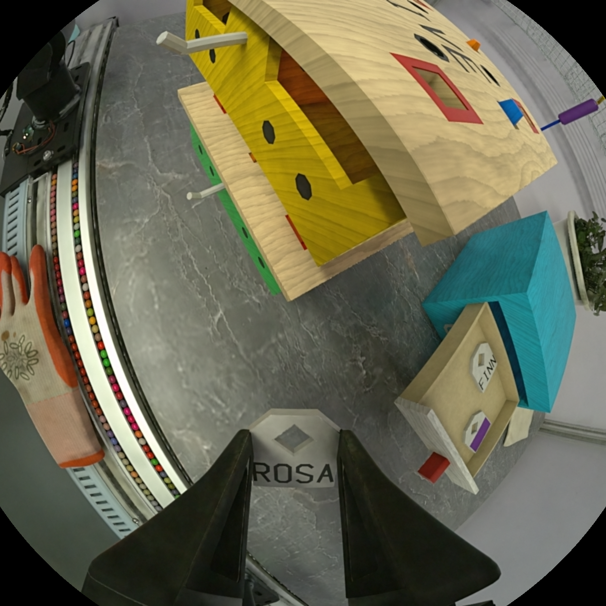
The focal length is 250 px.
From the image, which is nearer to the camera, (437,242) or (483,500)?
(437,242)

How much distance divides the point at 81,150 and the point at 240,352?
28.3cm

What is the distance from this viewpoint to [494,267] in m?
0.199

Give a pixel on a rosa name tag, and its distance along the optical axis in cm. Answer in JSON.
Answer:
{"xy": [273, 470], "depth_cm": 9.3}

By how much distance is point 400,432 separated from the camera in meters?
0.245

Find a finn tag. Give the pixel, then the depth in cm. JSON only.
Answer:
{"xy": [487, 360], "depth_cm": 20.0}

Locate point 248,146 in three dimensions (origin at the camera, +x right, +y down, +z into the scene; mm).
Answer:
(-20, -59, 80)

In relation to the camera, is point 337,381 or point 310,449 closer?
point 310,449

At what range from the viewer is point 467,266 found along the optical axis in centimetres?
24.7

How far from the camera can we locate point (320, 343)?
0.734ft

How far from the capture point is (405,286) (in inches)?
10.14

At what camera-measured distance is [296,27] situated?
0.025 m

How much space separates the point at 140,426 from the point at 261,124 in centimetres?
23.7

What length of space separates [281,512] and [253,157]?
30.6 centimetres

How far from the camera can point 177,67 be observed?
0.634 ft

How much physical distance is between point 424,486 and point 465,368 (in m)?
0.205

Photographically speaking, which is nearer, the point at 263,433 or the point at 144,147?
the point at 263,433

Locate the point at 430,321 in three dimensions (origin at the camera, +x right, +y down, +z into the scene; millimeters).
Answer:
(148, 21, 266)

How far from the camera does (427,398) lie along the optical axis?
0.581 ft

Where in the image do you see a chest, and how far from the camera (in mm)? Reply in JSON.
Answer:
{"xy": [530, 328], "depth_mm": 150}

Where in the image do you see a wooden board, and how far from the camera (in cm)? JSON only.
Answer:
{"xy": [455, 163], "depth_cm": 3.1}
